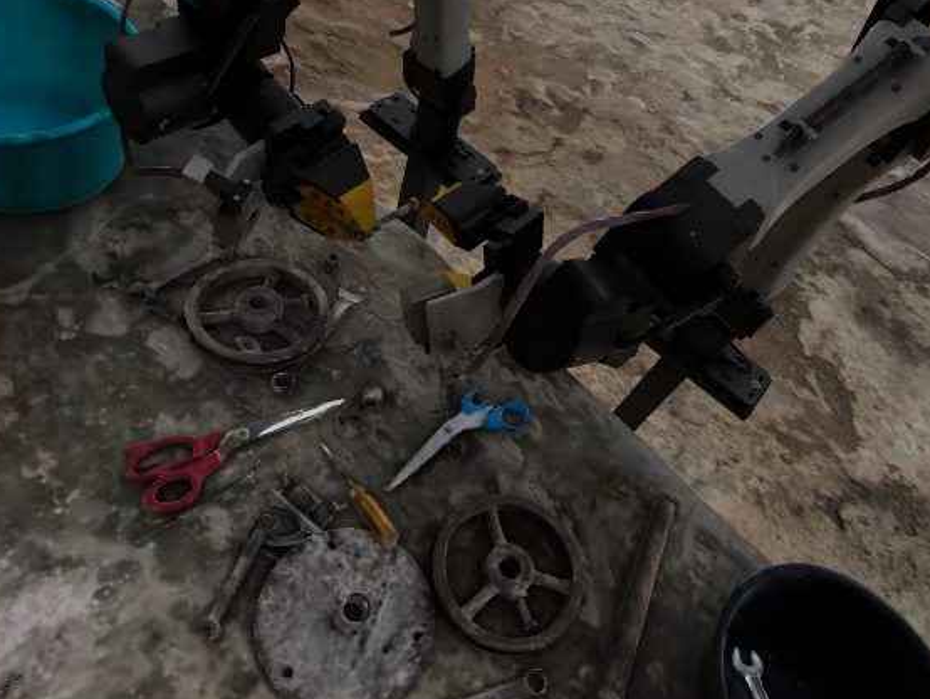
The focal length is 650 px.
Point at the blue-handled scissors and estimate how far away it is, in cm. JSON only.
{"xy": [477, 414], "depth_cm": 71.4}
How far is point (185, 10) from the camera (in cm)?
51.7
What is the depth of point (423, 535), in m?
0.63
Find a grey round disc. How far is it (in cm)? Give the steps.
Pixel: (291, 593)
Opposite edges: (255, 622), (434, 622)
Span in pixels = 434 − 255 = 179 px
Real span ≈ 15.4 cm
Distance from the camera = focal length × real span / span in pixels = 650 × 15.4 / 179 = 55.9 cm
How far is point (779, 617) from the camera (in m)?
0.63
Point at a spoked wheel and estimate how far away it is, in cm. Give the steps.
Pixel: (257, 311)
Opposite edges: (185, 315), (329, 315)
Span in pixels = 329 − 185 = 144 px
Real span ≈ 14.7 cm
Distance from the camera = focal length × real span / span in pixels = 650 × 14.7 / 144 = 66.4 cm
